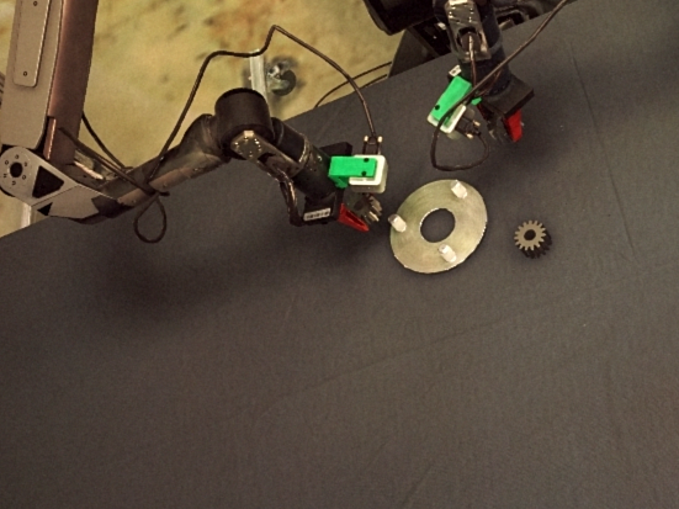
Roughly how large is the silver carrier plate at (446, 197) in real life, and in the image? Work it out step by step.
Actual span ≈ 13.7 cm
Edge pixels: (402, 263), (476, 189)
Apparent span = sqrt((476 - 402)^2 + (263 - 189)^2) = 105 px
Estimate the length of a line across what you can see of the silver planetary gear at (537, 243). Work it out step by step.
Actual span ≈ 4.5 cm
Edge pixels: (523, 226), (545, 254)
Apparent span = sqrt((545 - 523)^2 + (254 - 226)^2) = 36 px
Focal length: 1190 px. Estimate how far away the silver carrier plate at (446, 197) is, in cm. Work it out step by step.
Distance from the camera = focal length * actual span / apparent span = 1190 * 13.7 / 105 = 155.3 cm
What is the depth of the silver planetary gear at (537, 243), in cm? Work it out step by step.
Distance from the camera = focal length * actual span / apparent span = 1190 * 4.5 / 36 = 148.8 cm
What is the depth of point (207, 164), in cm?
138.2
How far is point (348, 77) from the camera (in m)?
1.487
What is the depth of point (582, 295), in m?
1.438
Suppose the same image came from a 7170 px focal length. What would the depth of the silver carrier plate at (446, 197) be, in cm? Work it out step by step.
Distance from the camera = focal length * actual span / apparent span = 7170 * 13.7 / 105 = 935.5 cm
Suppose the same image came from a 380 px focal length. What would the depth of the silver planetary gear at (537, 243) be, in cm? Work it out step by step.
Distance from the camera = focal length * actual span / apparent span = 380 * 4.5 / 36 = 47.5 cm
